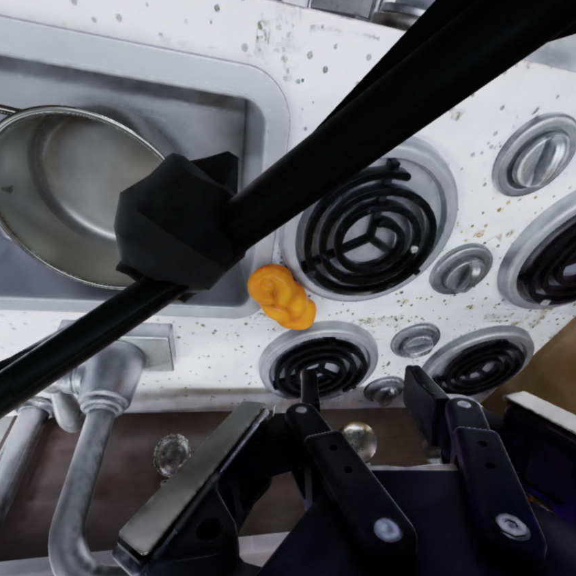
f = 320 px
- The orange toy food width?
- 3.8 cm
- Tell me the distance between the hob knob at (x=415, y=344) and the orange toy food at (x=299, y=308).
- 15.1 cm
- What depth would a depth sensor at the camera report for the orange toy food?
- 27.2 cm
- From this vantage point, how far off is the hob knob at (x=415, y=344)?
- 34.7 cm
